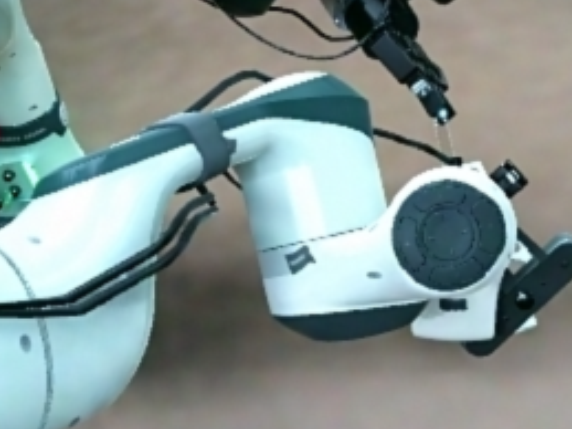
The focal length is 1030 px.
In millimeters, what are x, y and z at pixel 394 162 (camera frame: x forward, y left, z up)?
(1566, -165, 79)

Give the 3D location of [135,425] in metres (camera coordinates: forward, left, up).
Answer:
(1.267, 0.183, -0.259)

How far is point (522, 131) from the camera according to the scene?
1.586 meters

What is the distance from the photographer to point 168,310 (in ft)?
4.586

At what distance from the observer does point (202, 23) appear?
1.896m

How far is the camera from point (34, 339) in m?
0.496

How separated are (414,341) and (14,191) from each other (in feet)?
2.064

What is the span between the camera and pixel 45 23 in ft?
6.396

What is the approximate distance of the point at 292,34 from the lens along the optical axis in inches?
72.48

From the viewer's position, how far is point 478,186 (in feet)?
2.079

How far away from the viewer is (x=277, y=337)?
52.89 inches

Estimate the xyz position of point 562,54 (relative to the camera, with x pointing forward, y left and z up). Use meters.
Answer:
(1.717, -0.464, 0.269)

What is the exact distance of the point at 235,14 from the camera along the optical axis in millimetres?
1250
